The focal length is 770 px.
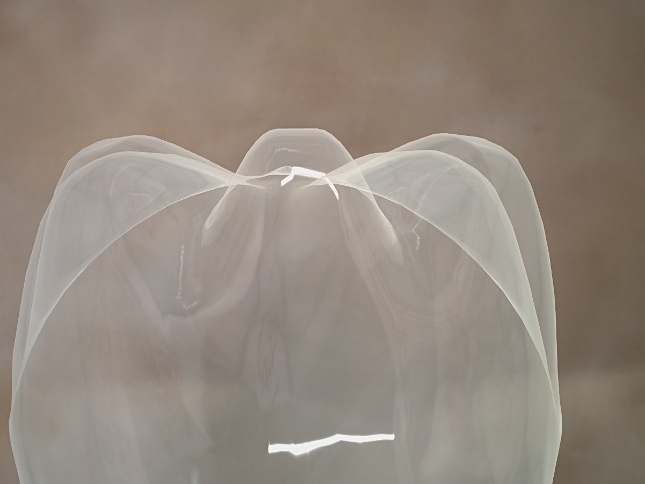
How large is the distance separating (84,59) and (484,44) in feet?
0.192

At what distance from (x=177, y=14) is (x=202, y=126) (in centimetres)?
1.6

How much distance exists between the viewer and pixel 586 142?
113 millimetres

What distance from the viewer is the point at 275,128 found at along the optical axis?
0.373ft

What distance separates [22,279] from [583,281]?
0.086 m

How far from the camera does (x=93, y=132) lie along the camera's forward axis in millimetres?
114

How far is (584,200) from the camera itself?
11.5 centimetres

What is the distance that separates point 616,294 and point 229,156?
0.062 meters

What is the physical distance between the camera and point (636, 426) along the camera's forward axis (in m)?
0.121

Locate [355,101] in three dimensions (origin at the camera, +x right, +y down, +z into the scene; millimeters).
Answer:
(5, -21, 113)

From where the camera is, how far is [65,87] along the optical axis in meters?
0.113

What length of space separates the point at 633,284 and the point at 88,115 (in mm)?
86

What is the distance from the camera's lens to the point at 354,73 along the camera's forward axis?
0.112 meters

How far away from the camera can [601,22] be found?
0.110m

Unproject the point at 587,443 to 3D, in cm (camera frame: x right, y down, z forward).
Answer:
(4.2, 3.2, 12.2)

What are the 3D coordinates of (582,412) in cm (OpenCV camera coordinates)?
(4.1, 2.7, 12.1)

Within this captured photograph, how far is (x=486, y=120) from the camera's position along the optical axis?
113 mm
